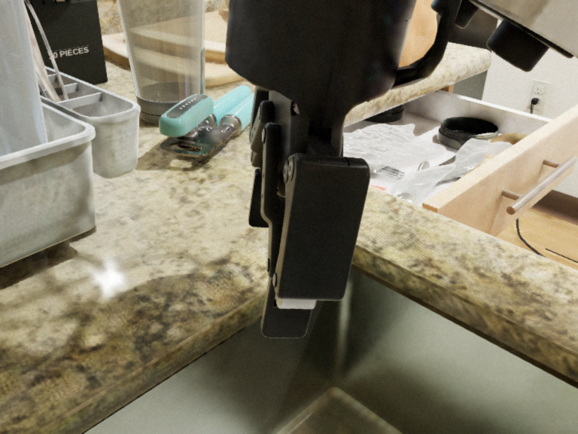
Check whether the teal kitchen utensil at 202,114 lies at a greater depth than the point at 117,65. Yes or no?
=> no
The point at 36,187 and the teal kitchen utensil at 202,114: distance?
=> roughly 22.5 cm
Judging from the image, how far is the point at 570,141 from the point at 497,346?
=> roughly 57.9 cm
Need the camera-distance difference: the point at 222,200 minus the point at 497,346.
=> roughly 11.4 cm
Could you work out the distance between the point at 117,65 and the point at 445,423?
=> roughly 66.7 cm
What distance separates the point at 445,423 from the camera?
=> roughly 39.0 cm
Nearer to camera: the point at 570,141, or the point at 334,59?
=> the point at 334,59
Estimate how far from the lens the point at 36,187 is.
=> roughly 32.2 cm
